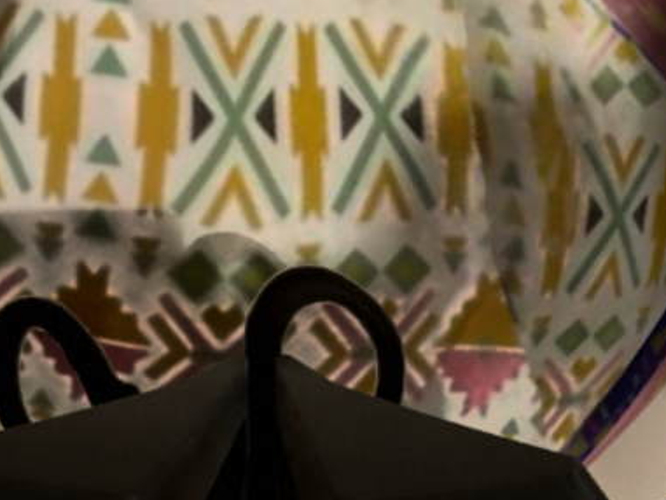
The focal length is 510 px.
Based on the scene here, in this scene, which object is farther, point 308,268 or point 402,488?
point 308,268

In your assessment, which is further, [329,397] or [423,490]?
[329,397]

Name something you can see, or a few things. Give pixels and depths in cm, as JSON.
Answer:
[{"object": "blue wrapping paper", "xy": [582, 444], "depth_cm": 15.8}]

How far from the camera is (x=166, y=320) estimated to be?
124 mm

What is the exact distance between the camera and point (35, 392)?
0.121 m

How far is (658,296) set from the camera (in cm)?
15.0

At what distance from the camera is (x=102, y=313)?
121 millimetres

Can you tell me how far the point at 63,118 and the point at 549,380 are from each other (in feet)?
0.515

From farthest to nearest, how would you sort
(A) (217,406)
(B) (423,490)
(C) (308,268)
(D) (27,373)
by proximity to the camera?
(D) (27,373) > (C) (308,268) > (A) (217,406) > (B) (423,490)

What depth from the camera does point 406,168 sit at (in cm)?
12.8

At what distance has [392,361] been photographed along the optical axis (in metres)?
0.098

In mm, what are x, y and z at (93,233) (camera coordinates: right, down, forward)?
(-59, -4, 117)

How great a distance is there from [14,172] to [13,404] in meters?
0.059

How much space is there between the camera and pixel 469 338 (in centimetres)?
13.9

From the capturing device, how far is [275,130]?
0.121 meters

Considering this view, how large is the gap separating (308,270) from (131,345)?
59 mm

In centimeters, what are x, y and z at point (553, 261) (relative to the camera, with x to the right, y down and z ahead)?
(6.4, 0.4, 14.0)

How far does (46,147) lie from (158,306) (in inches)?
1.96
